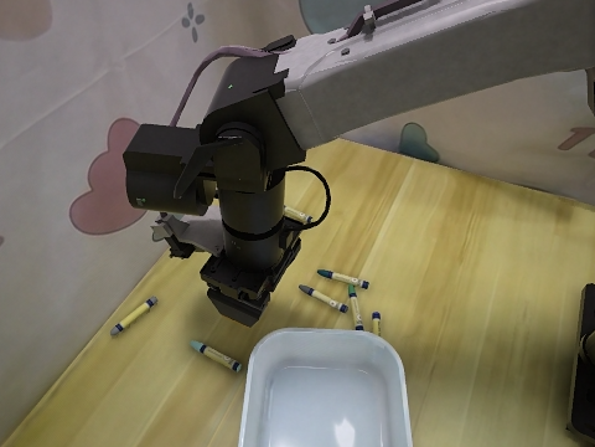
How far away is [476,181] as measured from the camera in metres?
0.735

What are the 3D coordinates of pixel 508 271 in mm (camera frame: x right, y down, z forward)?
(289, 65, 616)

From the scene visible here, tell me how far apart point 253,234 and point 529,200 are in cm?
51.6

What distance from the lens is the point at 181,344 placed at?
0.551 metres

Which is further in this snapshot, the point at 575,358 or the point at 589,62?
the point at 575,358

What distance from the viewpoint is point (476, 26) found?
233 mm

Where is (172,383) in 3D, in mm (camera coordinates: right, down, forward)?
(-149, 190, 518)

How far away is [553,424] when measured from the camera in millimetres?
484

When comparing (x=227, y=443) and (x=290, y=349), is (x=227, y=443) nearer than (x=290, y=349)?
Yes

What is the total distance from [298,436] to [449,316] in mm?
244

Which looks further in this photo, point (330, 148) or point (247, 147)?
point (330, 148)

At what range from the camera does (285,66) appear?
275 mm

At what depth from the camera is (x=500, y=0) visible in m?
0.225

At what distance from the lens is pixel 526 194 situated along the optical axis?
0.714m

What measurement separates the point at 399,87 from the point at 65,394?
50.5cm

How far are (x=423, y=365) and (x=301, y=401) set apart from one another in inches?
5.94

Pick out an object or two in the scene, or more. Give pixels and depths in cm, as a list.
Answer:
- green crayon [357, 320]: 55.7 cm
- dark teal crayon [322, 272]: 61.0 cm

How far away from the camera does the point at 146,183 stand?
13.59 inches
